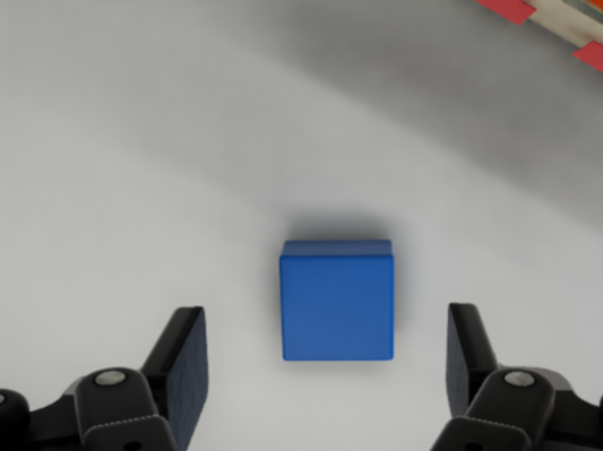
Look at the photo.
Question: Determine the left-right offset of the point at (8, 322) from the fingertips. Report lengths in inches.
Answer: left by 3.5 in

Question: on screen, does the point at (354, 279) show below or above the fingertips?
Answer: above

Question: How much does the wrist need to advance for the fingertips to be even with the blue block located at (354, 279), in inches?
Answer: 0.9 in

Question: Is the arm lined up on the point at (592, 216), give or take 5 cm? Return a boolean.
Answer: false

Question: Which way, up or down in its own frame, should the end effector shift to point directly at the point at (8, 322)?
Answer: down

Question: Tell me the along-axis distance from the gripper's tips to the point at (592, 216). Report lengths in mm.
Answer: 37 mm

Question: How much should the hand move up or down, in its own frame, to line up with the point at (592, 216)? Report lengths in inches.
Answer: up by 0.7 in

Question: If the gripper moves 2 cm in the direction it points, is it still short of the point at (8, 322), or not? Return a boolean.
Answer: true

